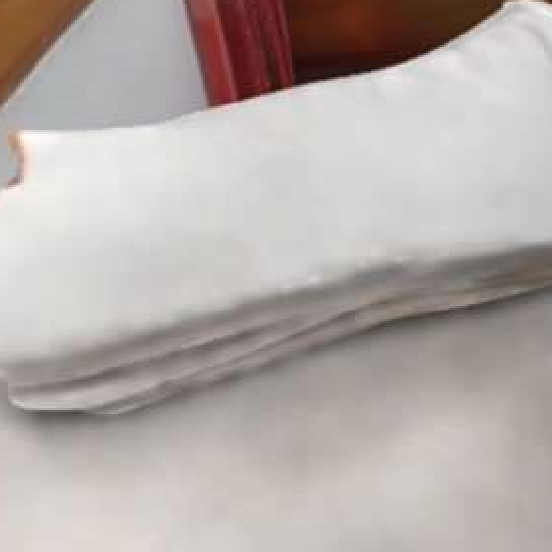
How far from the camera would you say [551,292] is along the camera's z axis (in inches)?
15.07

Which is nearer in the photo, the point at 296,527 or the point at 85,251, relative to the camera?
the point at 296,527

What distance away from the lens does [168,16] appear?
1.392 meters

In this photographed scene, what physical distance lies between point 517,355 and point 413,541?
131mm

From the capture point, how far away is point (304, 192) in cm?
39.8

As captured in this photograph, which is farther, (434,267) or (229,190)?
(229,190)

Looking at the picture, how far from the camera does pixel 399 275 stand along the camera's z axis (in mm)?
343

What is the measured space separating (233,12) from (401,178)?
1302 millimetres

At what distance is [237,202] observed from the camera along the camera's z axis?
40.2 cm

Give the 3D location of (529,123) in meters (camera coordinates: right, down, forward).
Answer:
(0.183, -0.105, 0.409)

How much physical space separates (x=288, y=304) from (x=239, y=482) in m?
0.104

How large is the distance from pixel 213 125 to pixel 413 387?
0.255 m

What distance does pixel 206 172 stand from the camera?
43.1cm

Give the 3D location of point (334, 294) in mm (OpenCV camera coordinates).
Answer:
(33, 11, 348)

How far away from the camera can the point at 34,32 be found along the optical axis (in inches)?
30.97

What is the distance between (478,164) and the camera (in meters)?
0.392
